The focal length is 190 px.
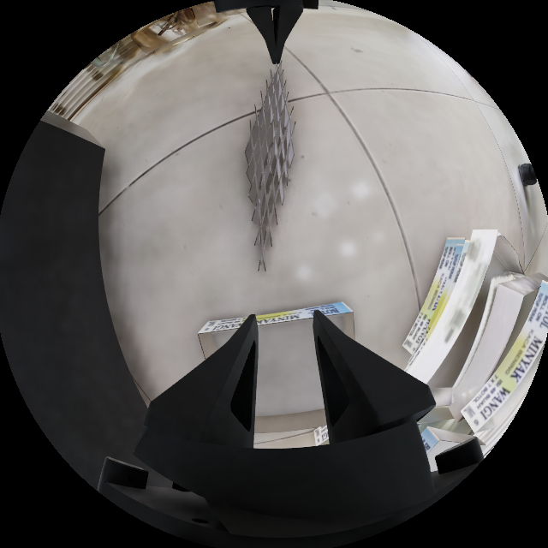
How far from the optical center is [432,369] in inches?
3.66

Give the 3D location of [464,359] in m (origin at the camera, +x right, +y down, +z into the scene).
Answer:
(0.195, 0.087, 0.114)

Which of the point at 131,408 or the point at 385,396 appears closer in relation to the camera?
the point at 385,396

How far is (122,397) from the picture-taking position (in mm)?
134

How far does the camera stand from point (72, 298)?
0.100 m

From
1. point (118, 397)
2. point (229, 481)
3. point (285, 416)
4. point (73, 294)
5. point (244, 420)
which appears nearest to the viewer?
point (229, 481)

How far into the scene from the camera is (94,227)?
129 mm

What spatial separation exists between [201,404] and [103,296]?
0.185 metres

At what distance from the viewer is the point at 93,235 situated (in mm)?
129

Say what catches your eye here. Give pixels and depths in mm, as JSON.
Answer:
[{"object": "grey cardboard divider grid", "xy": [278, 95], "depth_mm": 143}]

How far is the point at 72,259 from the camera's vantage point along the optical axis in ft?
0.336

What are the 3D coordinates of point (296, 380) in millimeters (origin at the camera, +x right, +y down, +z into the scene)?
(26, 121, 195)

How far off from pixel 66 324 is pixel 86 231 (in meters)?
0.087

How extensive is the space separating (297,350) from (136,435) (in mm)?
226

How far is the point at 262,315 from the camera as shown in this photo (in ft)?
0.599

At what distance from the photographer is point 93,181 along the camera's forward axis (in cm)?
11.7

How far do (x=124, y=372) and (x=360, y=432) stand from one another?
0.760ft

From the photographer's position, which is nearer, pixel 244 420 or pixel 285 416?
pixel 244 420
